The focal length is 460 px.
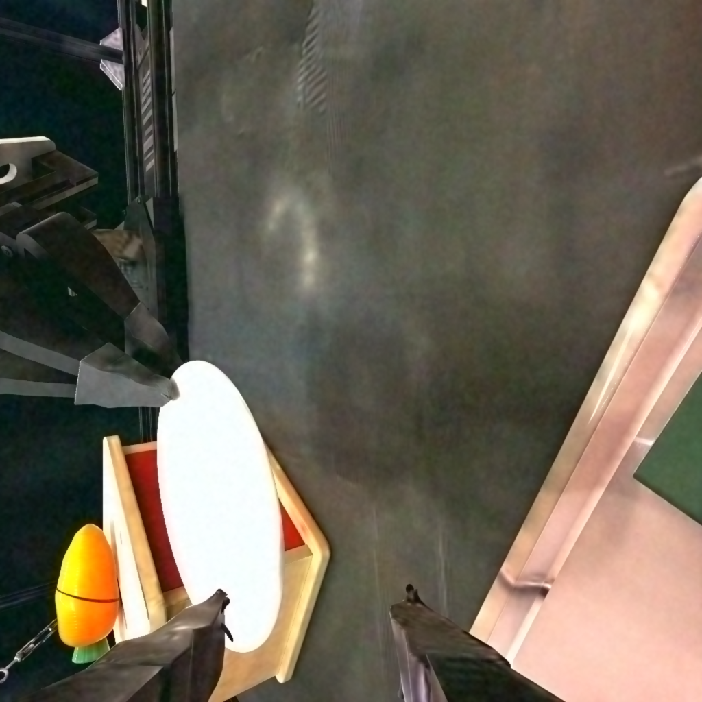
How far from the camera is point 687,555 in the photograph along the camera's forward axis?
0.127m

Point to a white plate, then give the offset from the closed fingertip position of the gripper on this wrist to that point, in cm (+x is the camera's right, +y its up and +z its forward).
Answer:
(212,417), offset (-4.2, 3.8, 6.3)

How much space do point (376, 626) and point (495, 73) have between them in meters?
0.275

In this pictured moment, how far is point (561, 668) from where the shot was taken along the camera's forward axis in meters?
0.161

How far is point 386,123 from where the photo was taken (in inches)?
8.76

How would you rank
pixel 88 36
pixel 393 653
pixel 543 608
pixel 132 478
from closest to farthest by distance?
1. pixel 543 608
2. pixel 393 653
3. pixel 132 478
4. pixel 88 36

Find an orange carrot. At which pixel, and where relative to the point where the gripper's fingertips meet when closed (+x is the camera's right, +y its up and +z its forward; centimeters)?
[84,618], offset (-15.6, -10.3, 17.7)

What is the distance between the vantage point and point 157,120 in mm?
512

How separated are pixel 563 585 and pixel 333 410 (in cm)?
15.4

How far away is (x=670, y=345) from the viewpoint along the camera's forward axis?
0.125 m

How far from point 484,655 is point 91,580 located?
298 mm

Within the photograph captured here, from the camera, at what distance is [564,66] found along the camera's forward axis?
14.9 cm

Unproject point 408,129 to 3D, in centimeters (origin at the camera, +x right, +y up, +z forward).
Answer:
(2.6, 10.2, 21.0)

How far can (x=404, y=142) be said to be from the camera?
8.39 inches

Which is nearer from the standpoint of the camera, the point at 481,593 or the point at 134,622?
the point at 481,593

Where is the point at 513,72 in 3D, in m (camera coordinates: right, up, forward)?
(0.058, 0.100, 0.164)

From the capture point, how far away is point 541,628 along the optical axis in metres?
0.166

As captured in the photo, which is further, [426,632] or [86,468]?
[86,468]

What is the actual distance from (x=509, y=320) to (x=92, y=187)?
0.202 meters
